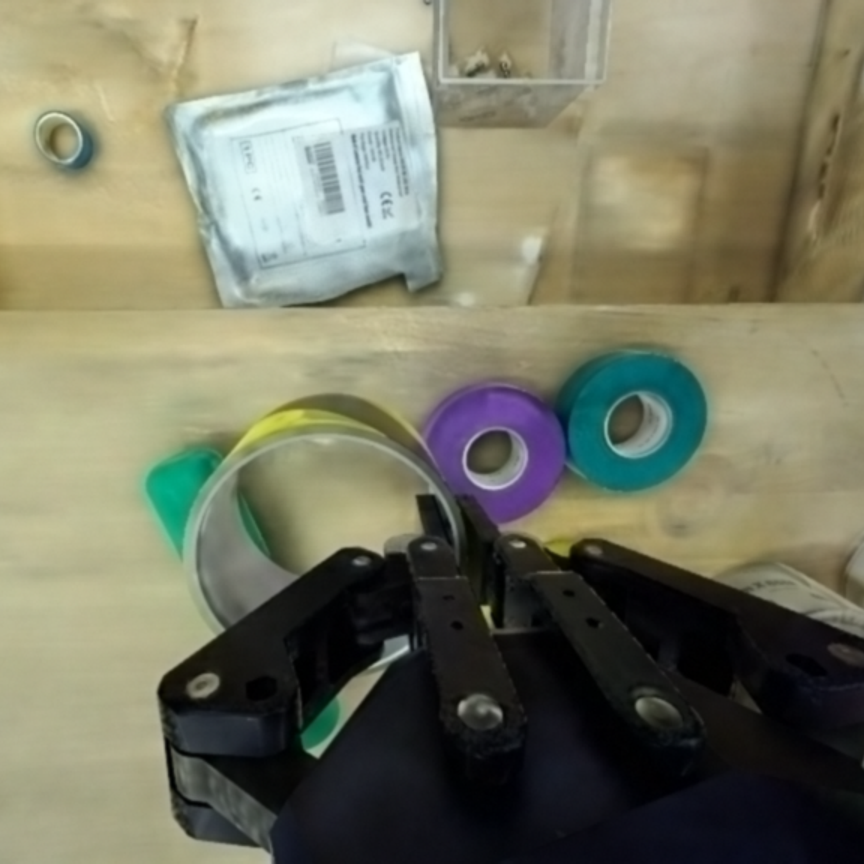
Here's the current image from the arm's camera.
Need the left-right offset of the silver bag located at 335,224 wrt the fingertips.
Answer:
left: 4.5 cm
Relative to the hand, does the teal tape roll located at 677,437 fall on the left or right?
Answer:
right
how far till the fingertips are even with the silver bag
Answer:
22.5 cm
Does the robot need to move its hand up or down, as its camera sees things, to point at the teal tape roll located at 677,437?
Answer:
up
Along the direction of approach, how far does the teal tape roll located at 677,437 lie ahead of the tips?
Answer:
6.9 cm
